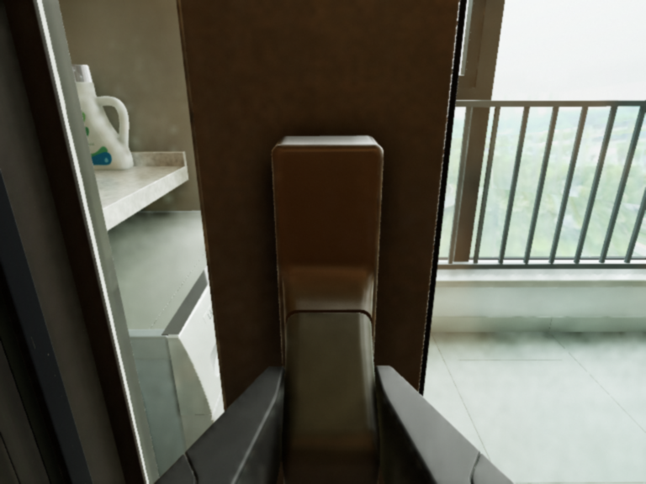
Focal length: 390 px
**Question:** the depth at the surface at (69, 149)?
A) 21.4 centimeters B) 7.5 centimeters C) 12.7 centimeters
**Answer:** A)

**Question:** Estimate how far from the lens the surface at (0, 351) is.
A) 18.2 centimeters B) 10.7 centimeters
**Answer:** A)

**Question:** Work out whether the surface at (135, 66) or the surface at (144, 453) is the more distant one.
A) the surface at (135, 66) B) the surface at (144, 453)
**Answer:** A)

**Question:** What's the depth to the surface at (152, 477)?
A) 76.5 centimeters B) 141.2 centimeters C) 41.4 centimeters D) 260.8 centimeters
**Answer:** C)

**Question:** What distance separates the surface at (131, 330) from the surface at (69, 149)?
A) 17.1 centimeters B) 75.5 centimeters C) 8.1 centimeters D) 35.9 centimeters
**Answer:** D)

